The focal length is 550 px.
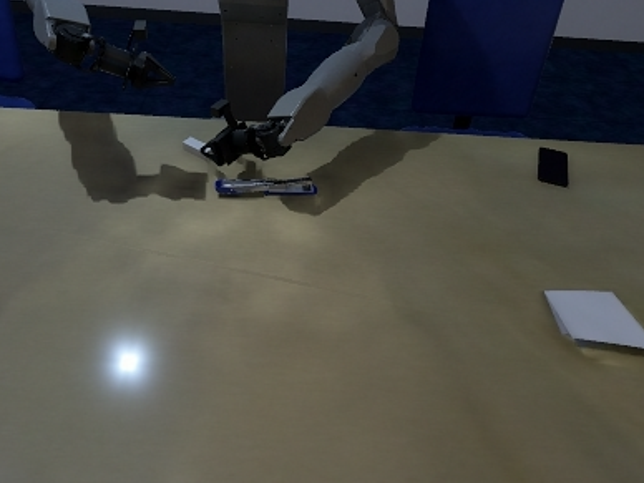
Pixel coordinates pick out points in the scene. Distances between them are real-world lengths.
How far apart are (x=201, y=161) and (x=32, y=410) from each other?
689 mm

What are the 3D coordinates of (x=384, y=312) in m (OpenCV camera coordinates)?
(0.120, 0.138, 1.075)

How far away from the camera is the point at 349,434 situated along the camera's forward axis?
2.946ft

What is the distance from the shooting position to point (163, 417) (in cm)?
89.1

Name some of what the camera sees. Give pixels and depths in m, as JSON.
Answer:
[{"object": "black phone", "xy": [551, 160], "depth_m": 1.472}, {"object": "folded white paper", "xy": [623, 327], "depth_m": 1.079}, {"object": "blue chair", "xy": [478, 47], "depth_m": 1.861}]

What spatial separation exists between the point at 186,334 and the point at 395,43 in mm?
888

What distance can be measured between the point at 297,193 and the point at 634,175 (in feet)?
2.987

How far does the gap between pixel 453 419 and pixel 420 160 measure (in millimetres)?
721

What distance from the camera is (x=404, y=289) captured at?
1.121m

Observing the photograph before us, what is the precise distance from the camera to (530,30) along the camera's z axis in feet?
6.014

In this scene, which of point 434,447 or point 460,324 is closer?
point 434,447

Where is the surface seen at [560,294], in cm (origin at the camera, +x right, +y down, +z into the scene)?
(48.6, 10.8, 113.6)

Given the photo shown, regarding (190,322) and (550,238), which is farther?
(550,238)

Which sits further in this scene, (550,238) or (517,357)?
(550,238)

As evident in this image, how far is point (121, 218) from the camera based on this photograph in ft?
3.935

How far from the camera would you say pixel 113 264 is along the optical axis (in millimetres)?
1105

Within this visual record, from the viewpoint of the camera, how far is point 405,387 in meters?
0.965

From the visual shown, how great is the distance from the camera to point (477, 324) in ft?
3.524
